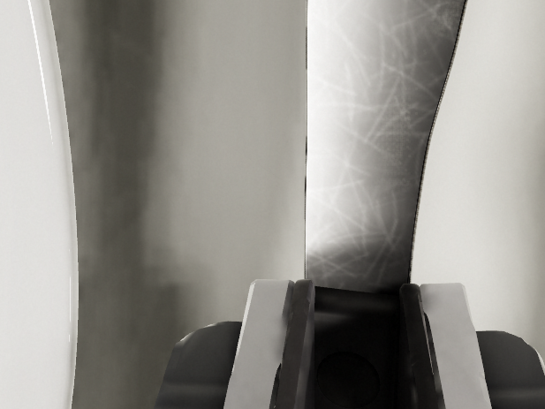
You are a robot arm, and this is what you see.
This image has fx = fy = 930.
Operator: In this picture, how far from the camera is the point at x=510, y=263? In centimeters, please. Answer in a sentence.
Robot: That's 13.5 cm.
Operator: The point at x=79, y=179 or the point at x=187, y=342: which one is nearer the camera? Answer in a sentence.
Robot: The closer one is the point at x=187, y=342.
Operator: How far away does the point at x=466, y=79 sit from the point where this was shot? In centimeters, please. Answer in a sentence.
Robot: The depth is 12.6 cm.
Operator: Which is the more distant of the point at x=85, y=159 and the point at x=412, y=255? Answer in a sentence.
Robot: The point at x=85, y=159 is the more distant one.
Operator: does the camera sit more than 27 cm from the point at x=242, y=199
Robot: No
